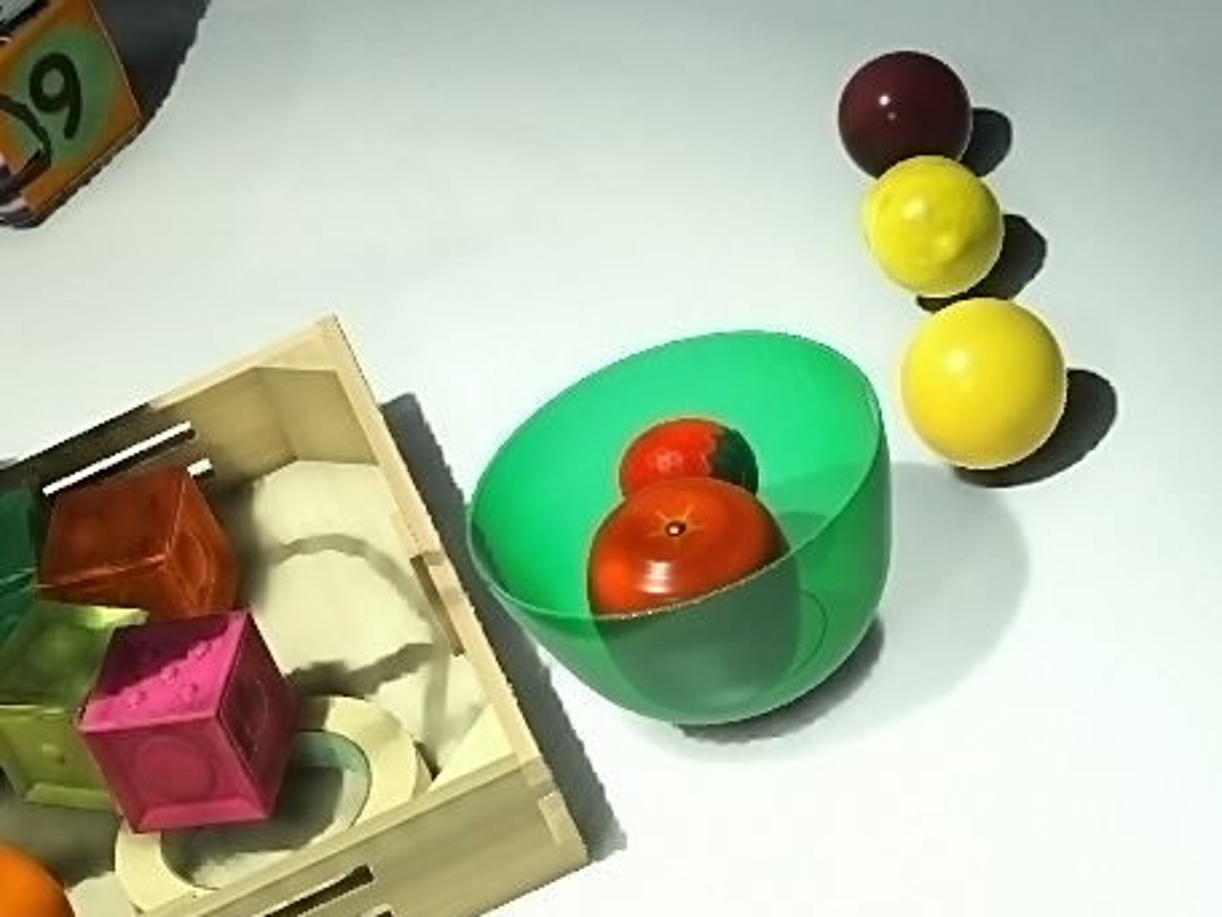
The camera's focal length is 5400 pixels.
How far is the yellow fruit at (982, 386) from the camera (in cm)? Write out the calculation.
Actual size ≈ 6.0 cm
Endpoints: (982, 298), (982, 469)
Apparent size = 469 − 298 = 171 px
Distance = focal length × actual size ÷ apparent size = 5400 × 6.0 ÷ 171 = 189.5 cm
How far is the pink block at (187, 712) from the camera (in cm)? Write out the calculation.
Actual size ≈ 7.2 cm
Endpoints: (175, 619), (203, 825)
Apparent size = √((203 − 175)² + (825 − 619)²) = 208 px
Distance = focal length × actual size ÷ apparent size = 5400 × 7.2 ÷ 208 = 186.9 cm
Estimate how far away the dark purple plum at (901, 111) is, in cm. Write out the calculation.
Actual size ≈ 5.0 cm
Endpoints: (839, 126), (967, 96)
Apparent size = √((967 − 839)² + (126 − 96)²) = 131 px
Distance = focal length × actual size ÷ apparent size = 5400 × 5.0 ÷ 131 = 206.1 cm
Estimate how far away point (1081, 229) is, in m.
2.01
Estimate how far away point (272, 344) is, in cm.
203.4
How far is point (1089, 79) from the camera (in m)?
2.08
